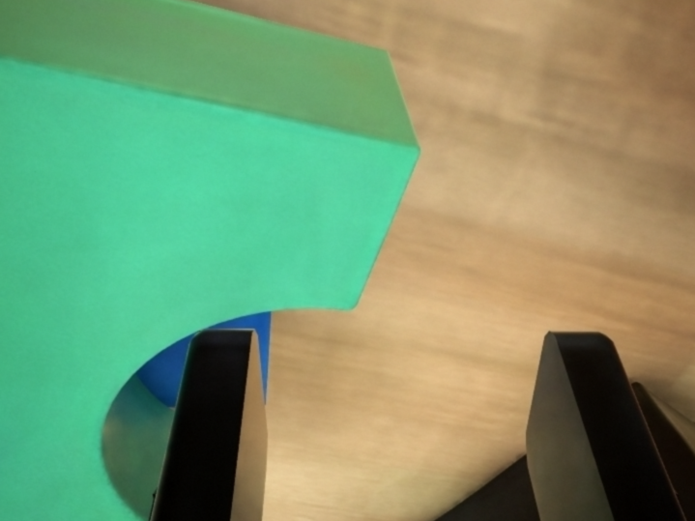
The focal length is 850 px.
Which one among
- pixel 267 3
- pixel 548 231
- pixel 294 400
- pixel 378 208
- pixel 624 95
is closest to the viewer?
pixel 378 208

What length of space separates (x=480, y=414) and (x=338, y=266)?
158mm

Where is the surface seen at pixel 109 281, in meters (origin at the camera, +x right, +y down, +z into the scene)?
(-0.040, 0.004, 0.142)

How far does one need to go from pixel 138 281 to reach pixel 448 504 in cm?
20.8

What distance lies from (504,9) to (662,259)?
0.317 ft

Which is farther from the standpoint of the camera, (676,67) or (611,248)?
(611,248)

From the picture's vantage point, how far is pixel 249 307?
149 millimetres

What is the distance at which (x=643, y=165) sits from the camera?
9.02 inches

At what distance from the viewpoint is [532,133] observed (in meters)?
0.220

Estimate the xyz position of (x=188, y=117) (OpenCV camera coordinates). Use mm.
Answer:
(-23, -21, 124)

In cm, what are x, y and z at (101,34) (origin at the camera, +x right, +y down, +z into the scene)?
(-3.8, -3.5, 13.0)

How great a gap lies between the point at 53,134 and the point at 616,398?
8.6 centimetres

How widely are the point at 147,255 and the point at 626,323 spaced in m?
0.176

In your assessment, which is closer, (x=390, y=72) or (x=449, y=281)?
(x=390, y=72)

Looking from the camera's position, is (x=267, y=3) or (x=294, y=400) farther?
(x=294, y=400)

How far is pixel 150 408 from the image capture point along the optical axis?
208 mm

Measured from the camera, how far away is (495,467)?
12.03 inches

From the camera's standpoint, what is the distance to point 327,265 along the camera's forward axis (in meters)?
0.145

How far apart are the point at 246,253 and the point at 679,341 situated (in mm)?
182

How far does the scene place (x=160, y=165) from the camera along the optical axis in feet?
0.422

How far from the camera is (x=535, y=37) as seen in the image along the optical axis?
0.203 metres

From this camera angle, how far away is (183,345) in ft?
0.666

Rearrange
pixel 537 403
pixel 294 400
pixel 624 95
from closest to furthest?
pixel 537 403
pixel 624 95
pixel 294 400
